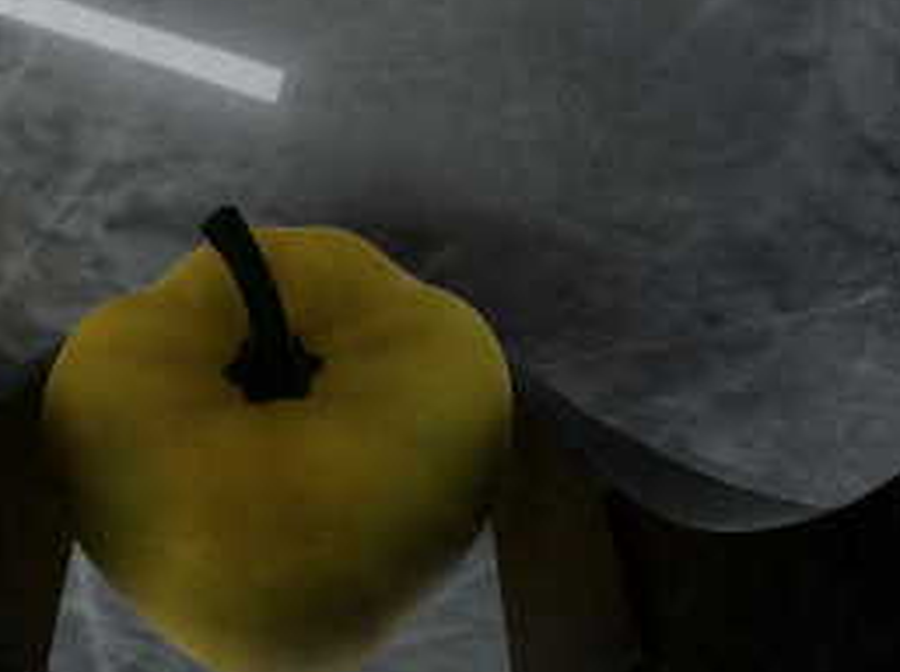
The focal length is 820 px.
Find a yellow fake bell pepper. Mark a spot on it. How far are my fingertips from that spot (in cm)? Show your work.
Where the fingertips would meet: pixel (286, 347), depth: about 14.5 cm
Yellow fake bell pepper: pixel (204, 439), depth: about 10.5 cm
Forward = object depth - fingertip depth = 10.5 - 14.5 = -4.0 cm
Right of the fingertips: about -0.8 cm
Down from the fingertips: about 0.7 cm
Distance = sqrt(forward^2 + right^2 + down^2) = sqrt((-4.0)^2 + (-0.8)^2 + 0.7^2) = 4.1 cm
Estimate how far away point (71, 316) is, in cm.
20.6
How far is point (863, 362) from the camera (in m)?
0.181
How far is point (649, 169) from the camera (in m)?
0.170
